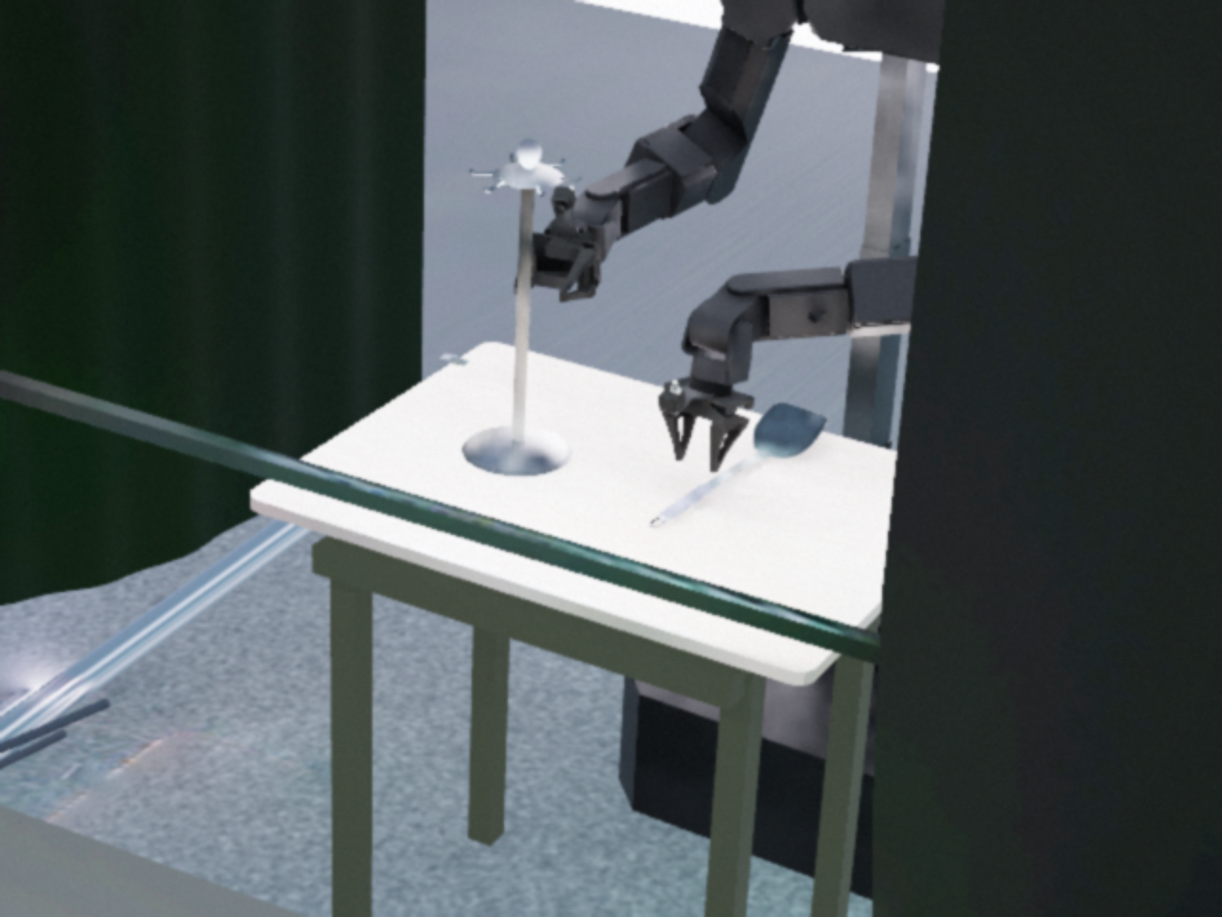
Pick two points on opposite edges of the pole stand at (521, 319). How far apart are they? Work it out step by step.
Actual size: about 45.2 cm
Opposite edges: (517, 477), (527, 137)
Size in pixels = sqrt((527 - 517)^2 + (477 - 137)^2) = 340 px
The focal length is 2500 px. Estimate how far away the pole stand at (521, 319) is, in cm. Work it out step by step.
Depth = focal length * actual size / size in pixels = 2500 * 45.2 / 340 = 332.4 cm
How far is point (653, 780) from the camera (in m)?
3.779
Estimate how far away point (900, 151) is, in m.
3.482
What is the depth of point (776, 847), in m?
3.703
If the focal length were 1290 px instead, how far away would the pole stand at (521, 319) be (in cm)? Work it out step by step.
Depth = focal length * actual size / size in pixels = 1290 * 45.2 / 340 = 171.5 cm
